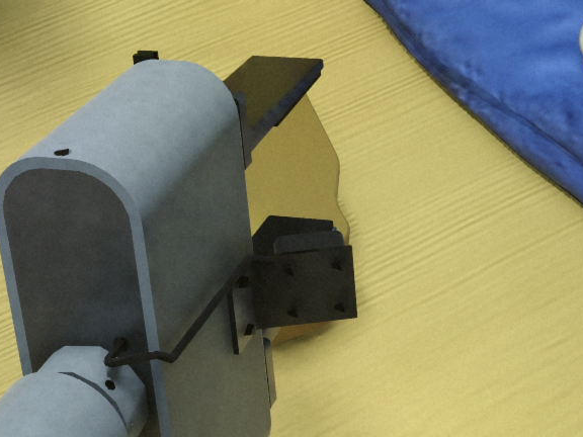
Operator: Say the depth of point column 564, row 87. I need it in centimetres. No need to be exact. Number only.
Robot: 91
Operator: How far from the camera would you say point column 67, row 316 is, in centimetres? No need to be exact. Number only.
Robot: 50
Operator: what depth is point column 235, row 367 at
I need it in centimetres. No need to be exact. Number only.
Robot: 55
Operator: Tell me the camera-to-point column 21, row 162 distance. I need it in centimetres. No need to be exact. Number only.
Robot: 48
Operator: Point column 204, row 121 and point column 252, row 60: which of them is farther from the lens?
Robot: point column 252, row 60
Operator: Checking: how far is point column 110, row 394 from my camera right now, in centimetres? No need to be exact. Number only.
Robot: 48
